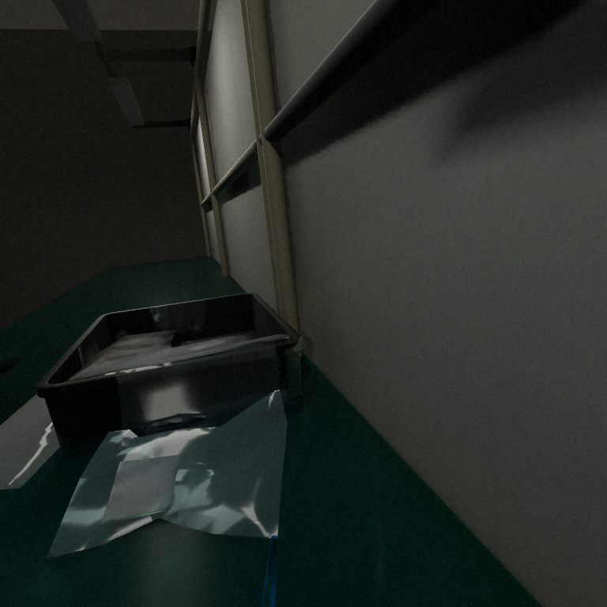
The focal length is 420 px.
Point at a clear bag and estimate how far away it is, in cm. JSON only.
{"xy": [189, 466], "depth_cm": 37.9}
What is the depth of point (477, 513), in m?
0.292
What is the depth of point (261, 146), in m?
0.670
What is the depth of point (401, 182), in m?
0.326
